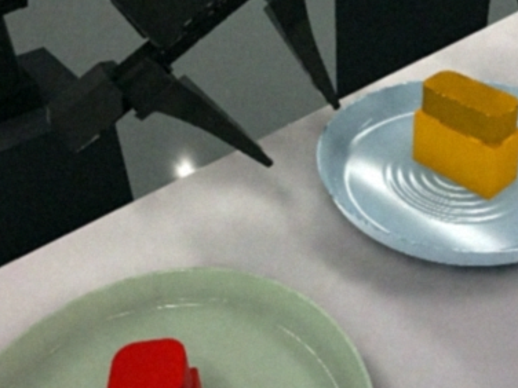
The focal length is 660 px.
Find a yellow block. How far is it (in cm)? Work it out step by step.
Location: (488, 135)
Endpoints: (449, 180), (488, 85)
Size in pixels = sqrt((488 - 449)^2 + (180 - 85)^2) = 103 px
True size: about 6.6 cm
Depth = focal length * true size / size in pixels = 660 * 6.6 / 103 = 42.3 cm
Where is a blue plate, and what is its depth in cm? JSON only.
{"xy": [369, 164], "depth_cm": 44.3}
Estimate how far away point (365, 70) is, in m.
0.87
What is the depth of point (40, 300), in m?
0.36
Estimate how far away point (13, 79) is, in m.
0.51
